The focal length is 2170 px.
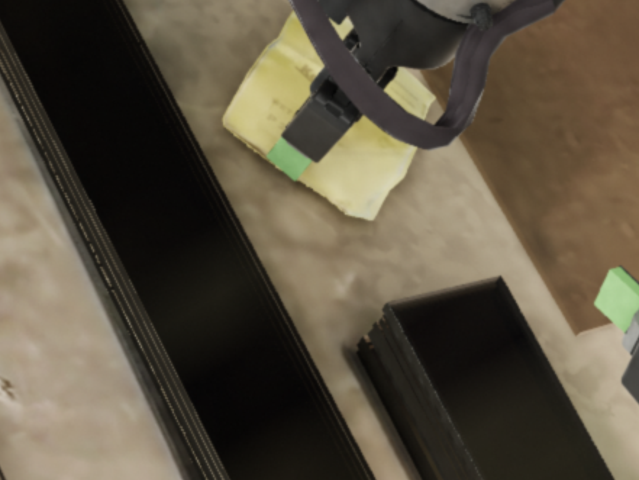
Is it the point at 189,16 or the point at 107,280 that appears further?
the point at 189,16

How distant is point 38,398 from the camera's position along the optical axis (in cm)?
114.5

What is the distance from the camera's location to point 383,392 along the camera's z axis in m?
1.247

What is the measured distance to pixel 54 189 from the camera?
48.30 inches

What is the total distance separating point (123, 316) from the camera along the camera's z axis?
1.195 metres

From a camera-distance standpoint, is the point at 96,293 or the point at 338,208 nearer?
the point at 96,293

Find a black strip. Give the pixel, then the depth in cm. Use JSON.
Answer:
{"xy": [93, 103], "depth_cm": 124.7}

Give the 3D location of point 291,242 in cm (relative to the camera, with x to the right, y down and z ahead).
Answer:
(-1.6, 0.2, 128.8)

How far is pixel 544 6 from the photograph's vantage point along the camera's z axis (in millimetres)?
1172

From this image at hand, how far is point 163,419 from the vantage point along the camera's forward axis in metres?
1.174

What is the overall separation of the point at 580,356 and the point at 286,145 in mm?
232

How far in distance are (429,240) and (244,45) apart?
169 mm

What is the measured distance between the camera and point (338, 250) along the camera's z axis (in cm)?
130.2

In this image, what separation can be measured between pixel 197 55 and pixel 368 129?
11.5 cm

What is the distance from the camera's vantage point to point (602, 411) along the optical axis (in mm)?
1331

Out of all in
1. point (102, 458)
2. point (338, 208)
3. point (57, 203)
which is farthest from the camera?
point (338, 208)

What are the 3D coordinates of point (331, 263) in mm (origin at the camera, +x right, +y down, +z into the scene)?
(7, 14, 1294)

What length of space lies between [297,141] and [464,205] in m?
0.174
